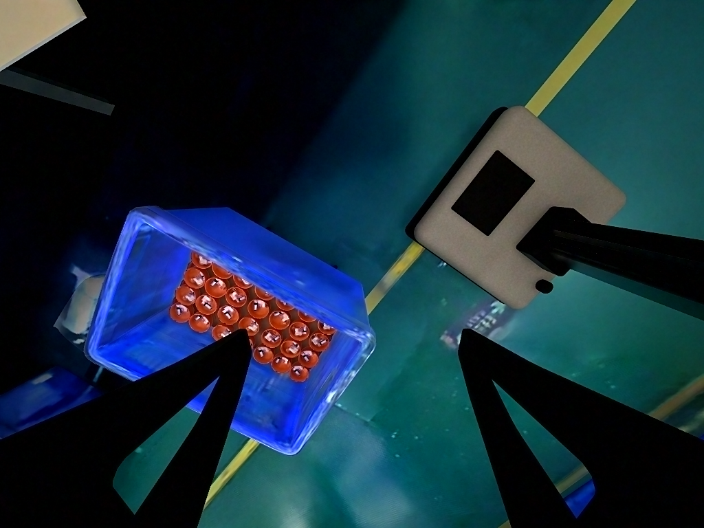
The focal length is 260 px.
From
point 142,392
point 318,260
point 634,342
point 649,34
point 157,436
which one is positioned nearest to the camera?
point 142,392

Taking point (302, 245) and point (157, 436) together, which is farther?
point (157, 436)

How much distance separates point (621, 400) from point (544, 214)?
1.098m

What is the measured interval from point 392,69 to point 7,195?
151.3cm

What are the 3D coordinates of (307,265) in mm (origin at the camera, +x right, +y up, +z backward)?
(-115, -4, -687)

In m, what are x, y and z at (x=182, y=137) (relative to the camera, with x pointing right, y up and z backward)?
(-0.604, 0.452, -0.941)

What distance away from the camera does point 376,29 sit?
0.839 meters

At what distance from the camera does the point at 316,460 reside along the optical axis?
4.457ft

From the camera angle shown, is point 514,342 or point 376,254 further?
point 514,342

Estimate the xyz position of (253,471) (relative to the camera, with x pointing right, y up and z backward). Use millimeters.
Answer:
(-519, -1090, -1389)

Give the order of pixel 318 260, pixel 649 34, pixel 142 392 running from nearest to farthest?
pixel 142 392
pixel 318 260
pixel 649 34

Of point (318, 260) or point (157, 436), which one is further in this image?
point (157, 436)

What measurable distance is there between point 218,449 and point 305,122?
1.004m

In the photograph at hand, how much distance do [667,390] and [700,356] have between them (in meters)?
0.198

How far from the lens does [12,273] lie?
3.624 ft

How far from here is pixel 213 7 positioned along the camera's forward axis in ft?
2.732

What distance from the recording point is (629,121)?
894 mm

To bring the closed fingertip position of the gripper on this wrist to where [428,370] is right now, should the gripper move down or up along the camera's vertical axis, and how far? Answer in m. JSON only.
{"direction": "down", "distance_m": 0.446}

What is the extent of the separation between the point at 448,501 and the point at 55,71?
8.228ft

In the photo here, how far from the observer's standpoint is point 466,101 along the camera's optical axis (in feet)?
2.916

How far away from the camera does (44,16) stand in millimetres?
219

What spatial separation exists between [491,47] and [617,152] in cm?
57.3

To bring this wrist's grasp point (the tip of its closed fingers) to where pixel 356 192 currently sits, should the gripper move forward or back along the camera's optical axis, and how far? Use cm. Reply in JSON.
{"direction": "forward", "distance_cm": 86.8}

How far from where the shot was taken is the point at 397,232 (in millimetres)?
1019

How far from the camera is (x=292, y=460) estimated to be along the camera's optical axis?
136.3 centimetres

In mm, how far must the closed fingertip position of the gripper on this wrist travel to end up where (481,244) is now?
828

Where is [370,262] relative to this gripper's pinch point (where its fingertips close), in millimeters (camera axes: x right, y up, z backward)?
(72, 37, -943)
